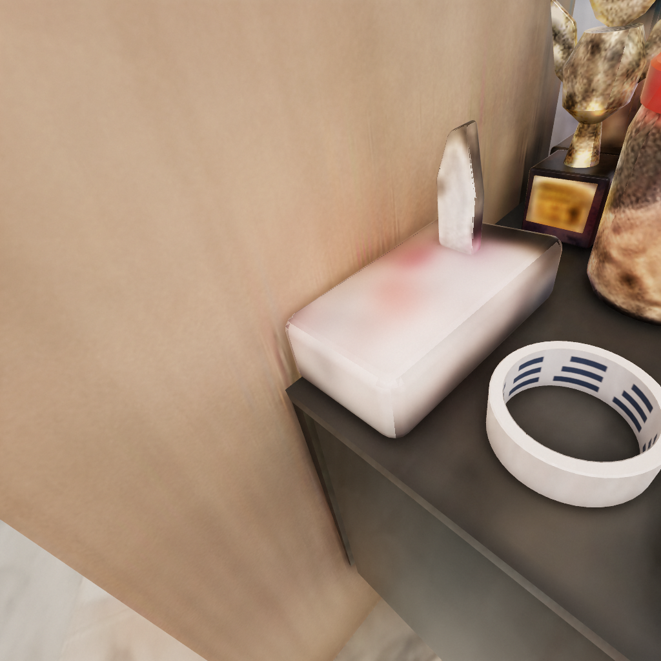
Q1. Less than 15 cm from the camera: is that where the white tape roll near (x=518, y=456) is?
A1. Nope

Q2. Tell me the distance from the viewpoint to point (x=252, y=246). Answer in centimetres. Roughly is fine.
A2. 25

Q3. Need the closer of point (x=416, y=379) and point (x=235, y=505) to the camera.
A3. point (x=416, y=379)

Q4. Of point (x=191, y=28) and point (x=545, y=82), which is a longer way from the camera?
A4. point (x=545, y=82)

